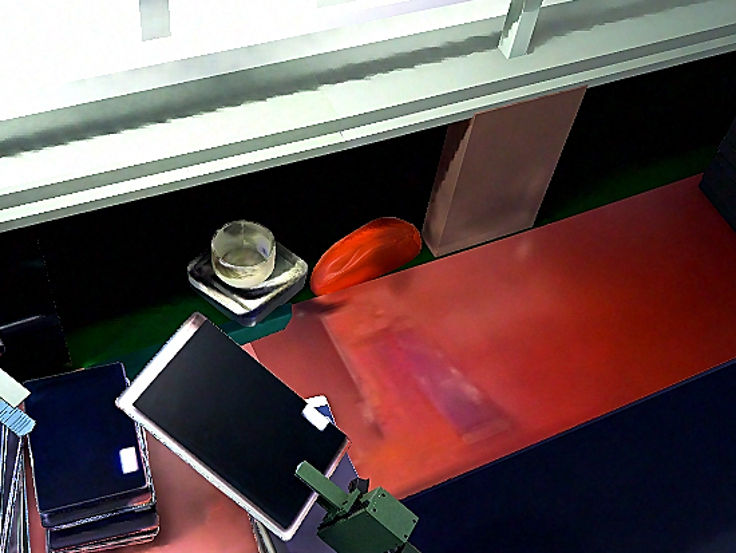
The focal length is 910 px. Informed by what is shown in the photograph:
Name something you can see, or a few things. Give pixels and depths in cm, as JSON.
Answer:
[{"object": "black tray", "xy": [733, 185], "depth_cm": 193.8}, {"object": "whitish pot", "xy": [234, 259], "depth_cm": 171.9}, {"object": "long rail", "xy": [189, 147], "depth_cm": 135.5}]

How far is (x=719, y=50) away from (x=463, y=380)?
0.800 meters

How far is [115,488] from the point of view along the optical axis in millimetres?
1343

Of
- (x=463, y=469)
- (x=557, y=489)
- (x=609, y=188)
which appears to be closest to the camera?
(x=463, y=469)

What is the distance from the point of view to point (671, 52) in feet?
5.583

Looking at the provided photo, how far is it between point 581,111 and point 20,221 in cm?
138.0

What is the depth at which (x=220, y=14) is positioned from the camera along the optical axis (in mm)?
1222

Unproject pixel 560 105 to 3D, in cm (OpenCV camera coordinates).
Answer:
(34.4, -30.7, 163.7)

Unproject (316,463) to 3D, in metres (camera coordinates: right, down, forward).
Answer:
(-0.072, 0.262, 1.274)

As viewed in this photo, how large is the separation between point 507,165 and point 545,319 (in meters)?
0.307

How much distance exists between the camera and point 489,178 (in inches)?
67.49

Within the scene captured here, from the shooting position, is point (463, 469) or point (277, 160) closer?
point (277, 160)

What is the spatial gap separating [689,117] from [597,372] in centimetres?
84.6

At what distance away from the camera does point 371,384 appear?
5.337 ft

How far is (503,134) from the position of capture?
162.8 cm

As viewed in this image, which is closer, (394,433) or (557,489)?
(394,433)

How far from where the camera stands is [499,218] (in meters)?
1.843

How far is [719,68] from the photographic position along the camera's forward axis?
2.355m
